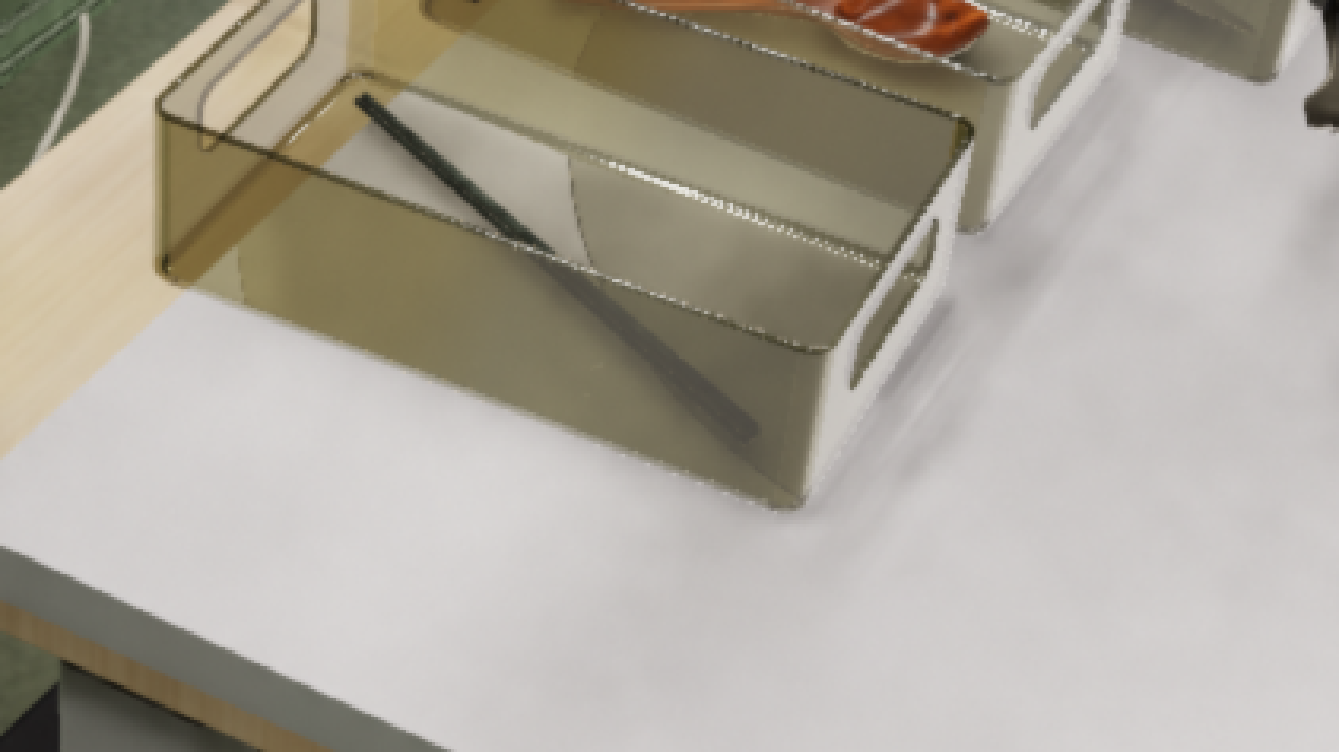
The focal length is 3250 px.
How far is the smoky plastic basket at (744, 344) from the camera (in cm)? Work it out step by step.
Actual size ≈ 27.6 cm
Opposite edges: (193, 61), (916, 332)
Size in the image = √((916 − 193)² + (332 − 61)²) = 772 px
Depth = focal length × actual size / size in the image = 3250 × 27.6 / 772 = 116.2 cm
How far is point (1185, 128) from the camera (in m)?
1.353
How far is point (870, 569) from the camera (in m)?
1.111
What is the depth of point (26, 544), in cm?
104.9
